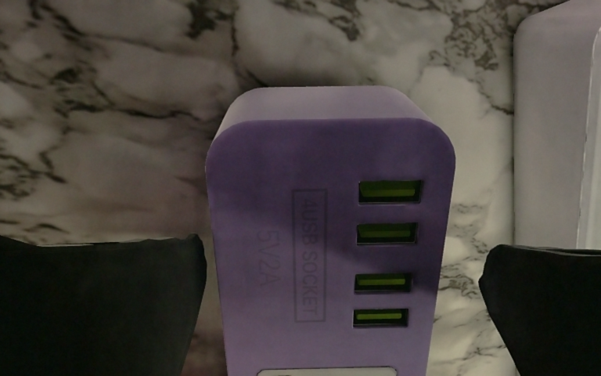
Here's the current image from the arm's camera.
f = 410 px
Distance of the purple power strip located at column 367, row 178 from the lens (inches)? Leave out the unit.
3.2
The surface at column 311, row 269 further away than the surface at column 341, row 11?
no
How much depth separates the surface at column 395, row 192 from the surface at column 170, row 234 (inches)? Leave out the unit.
1.1
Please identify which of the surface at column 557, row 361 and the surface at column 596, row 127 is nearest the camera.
surface at column 557, row 361
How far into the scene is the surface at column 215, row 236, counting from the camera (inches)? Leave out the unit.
3.4
